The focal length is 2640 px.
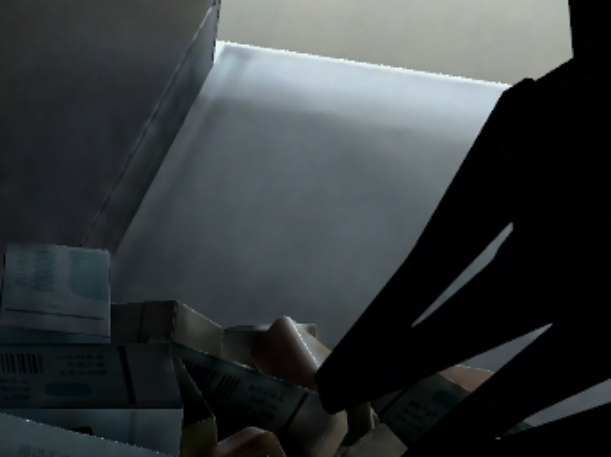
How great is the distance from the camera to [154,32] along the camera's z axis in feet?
3.023

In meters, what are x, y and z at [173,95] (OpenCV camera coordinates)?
(-0.051, -0.051, 1.016)

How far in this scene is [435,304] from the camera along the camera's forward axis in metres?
0.872

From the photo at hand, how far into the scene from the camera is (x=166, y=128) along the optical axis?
1009 millimetres

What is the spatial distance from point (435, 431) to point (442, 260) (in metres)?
0.037

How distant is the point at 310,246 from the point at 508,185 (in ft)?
1.153

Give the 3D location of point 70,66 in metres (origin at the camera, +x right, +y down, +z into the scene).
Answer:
(-0.066, -0.045, 0.738)

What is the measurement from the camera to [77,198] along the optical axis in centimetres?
79.3

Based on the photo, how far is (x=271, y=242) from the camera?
908 mm

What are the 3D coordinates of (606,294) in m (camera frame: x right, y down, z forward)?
(0.062, 0.014, 0.545)

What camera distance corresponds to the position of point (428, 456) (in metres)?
0.550

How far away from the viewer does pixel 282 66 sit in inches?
44.01

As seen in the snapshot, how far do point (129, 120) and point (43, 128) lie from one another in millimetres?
183

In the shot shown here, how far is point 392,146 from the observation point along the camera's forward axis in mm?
1031

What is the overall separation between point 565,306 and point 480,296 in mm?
23

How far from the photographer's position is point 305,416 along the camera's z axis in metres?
0.635
